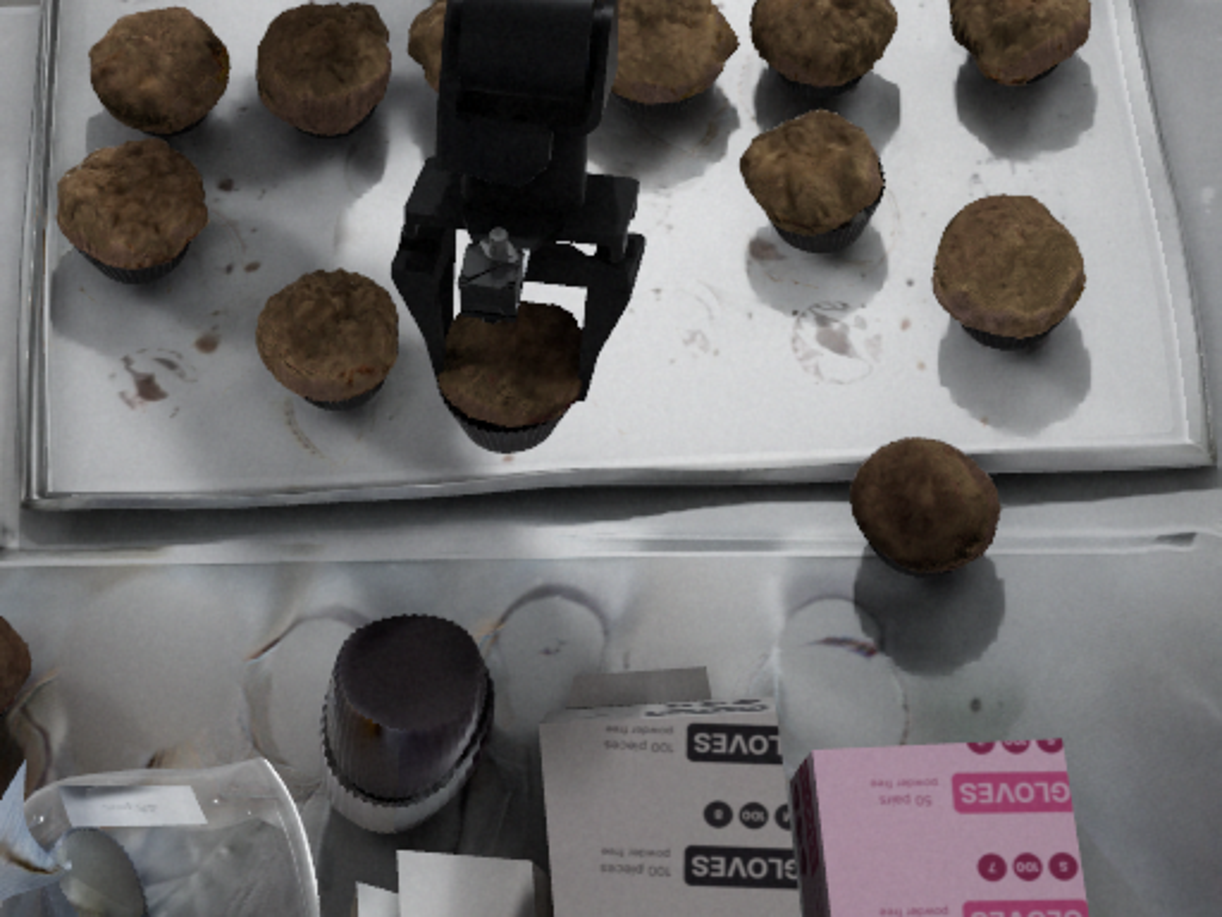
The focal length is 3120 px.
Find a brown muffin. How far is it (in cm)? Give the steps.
Position in the image: (325, 366)
Edges: (267, 300), (391, 369)
Apparent size = √((391 − 267)² + (369 − 300)²) = 142 px
Physical size ≈ 7.6 cm
Distance from the camera = focal length × physical size ÷ apparent size = 3120 × 7.6 ÷ 142 = 167.0 cm
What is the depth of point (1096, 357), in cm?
163.6
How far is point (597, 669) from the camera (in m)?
1.55
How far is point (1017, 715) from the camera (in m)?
1.54
